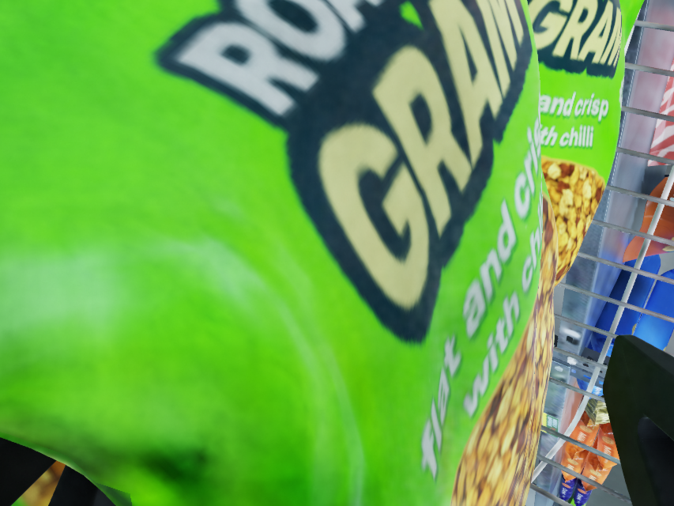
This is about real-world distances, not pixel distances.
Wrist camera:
the spot at column 310, row 90 distance from the spot at column 264, row 16: 0.4 inches
measured depth of the spot at column 30, row 443: 2.6 inches
estimated 3D distance, the spot at column 30, row 443 to the spot at column 284, row 66: 2.0 inches
lens-to-spot at column 254, row 419 distance: 2.7 inches
distance camera to the spot at column 97, row 477: 2.7 inches
